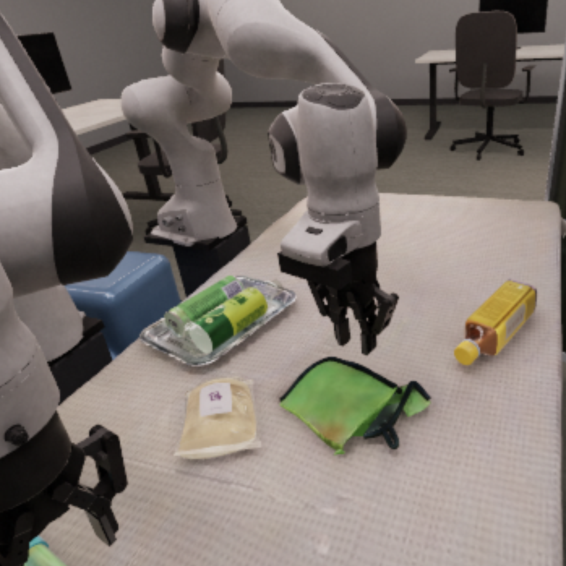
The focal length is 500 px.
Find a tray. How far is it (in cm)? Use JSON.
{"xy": [171, 346], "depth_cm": 87.2}
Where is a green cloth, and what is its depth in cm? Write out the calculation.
Position in the image: (349, 396)
Edge pixels: (322, 441), (380, 376)
Apparent size = √((380 - 322)² + (441 - 376)²) = 87 px
Real size ≈ 12.3 cm
Depth = focal length × real size / apparent size = 500 × 12.3 / 87 = 70.7 cm
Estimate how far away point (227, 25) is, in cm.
70.7
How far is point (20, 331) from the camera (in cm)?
32.3
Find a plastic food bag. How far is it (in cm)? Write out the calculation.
Position in the image: (219, 432)
Edge pixels: (181, 421), (256, 411)
Apparent size = √((256 - 181)² + (421 - 411)²) = 76 px
Real size ≈ 9.9 cm
Depth = focal length × real size / apparent size = 500 × 9.9 / 76 = 65.1 cm
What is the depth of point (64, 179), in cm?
36.4
